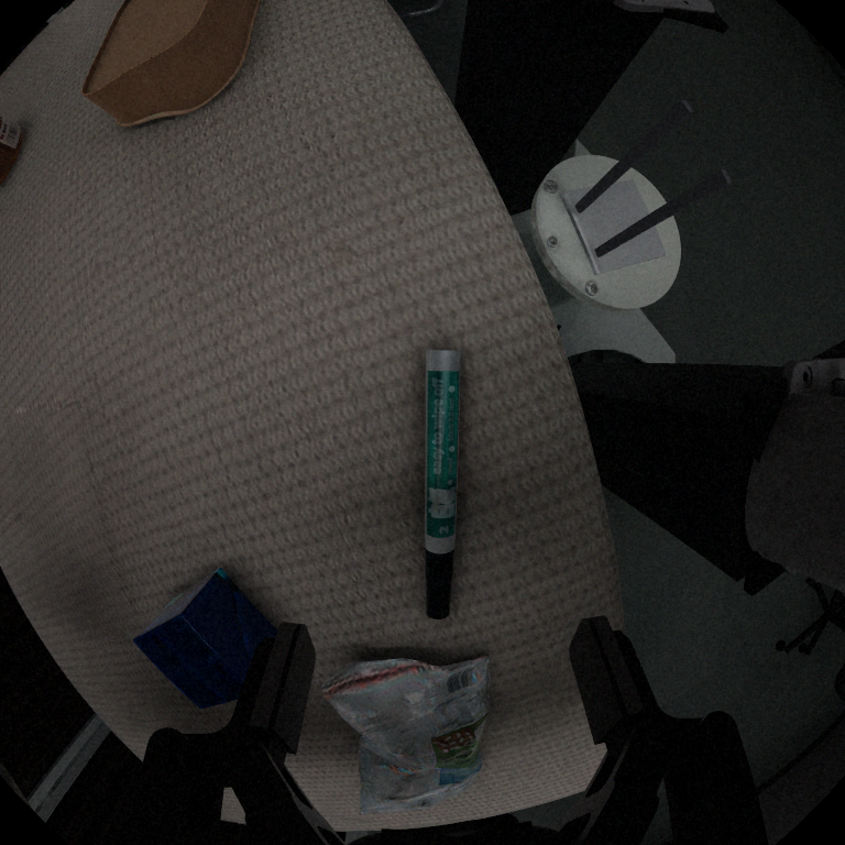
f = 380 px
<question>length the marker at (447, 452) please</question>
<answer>10.1 cm</answer>
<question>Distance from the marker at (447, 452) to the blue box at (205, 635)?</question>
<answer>16.3 cm</answer>
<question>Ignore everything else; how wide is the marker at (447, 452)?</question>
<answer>1.6 cm</answer>
